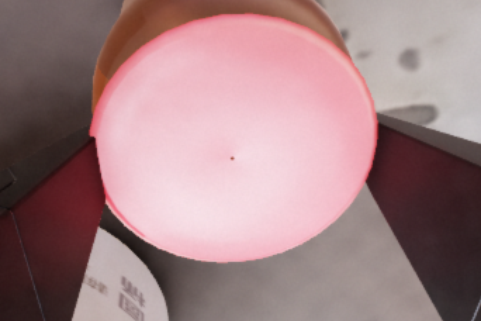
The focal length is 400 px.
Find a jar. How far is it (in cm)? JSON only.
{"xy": [221, 127], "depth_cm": 9.4}
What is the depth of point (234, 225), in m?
0.107
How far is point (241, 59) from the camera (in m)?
0.085
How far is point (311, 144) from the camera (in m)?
0.096
